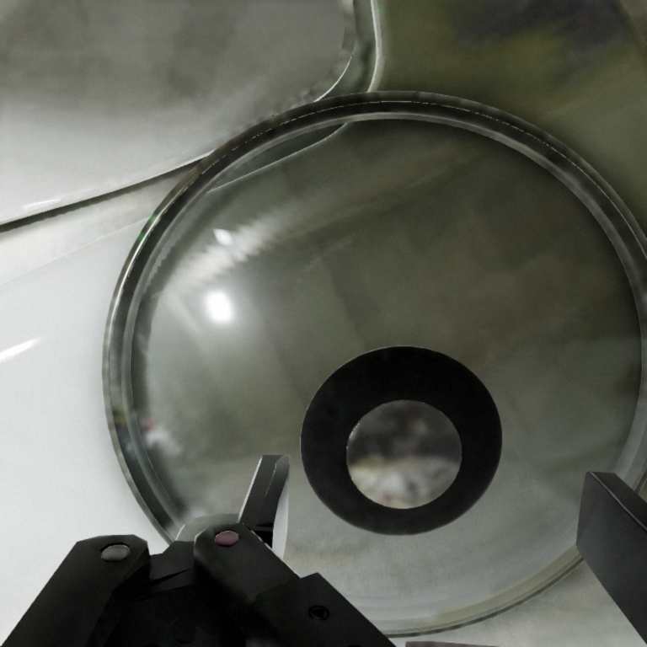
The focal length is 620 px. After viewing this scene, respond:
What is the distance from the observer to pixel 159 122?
219 millimetres

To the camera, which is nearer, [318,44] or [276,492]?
[276,492]

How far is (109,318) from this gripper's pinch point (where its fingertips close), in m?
0.11

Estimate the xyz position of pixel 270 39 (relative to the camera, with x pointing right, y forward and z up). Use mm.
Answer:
(-19, 216, 99)

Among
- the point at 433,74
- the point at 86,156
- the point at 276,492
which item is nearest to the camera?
the point at 276,492

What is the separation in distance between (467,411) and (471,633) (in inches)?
4.97

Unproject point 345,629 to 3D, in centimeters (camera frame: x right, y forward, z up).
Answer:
(0.3, 8.1, -4.0)

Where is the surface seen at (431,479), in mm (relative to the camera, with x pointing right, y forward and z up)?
(27, 157, -40)

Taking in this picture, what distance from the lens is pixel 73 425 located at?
21.8cm

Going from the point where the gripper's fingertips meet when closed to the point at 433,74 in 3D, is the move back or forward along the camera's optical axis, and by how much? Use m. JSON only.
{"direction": "forward", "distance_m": 0.037}

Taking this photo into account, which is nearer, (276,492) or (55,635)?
(55,635)

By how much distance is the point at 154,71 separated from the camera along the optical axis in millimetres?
225

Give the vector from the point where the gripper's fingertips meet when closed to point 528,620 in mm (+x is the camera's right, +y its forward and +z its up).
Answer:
(50, 70, -71)

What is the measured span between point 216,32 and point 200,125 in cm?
3.7

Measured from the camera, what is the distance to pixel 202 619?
0.347 ft

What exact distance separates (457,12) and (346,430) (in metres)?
0.14

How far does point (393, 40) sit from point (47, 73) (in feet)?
0.43

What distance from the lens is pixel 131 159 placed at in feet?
0.71

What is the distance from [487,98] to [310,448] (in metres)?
0.12

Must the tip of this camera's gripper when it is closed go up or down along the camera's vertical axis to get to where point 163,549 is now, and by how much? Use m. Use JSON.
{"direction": "down", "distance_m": 0.042}

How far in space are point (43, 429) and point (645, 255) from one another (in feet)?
0.69

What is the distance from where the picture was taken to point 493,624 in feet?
0.77

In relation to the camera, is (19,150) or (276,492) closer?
(276,492)

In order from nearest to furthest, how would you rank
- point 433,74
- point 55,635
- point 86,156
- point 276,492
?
point 55,635
point 276,492
point 433,74
point 86,156

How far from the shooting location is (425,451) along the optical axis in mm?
155

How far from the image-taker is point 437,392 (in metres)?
0.15

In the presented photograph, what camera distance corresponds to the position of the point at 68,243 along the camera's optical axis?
230 mm
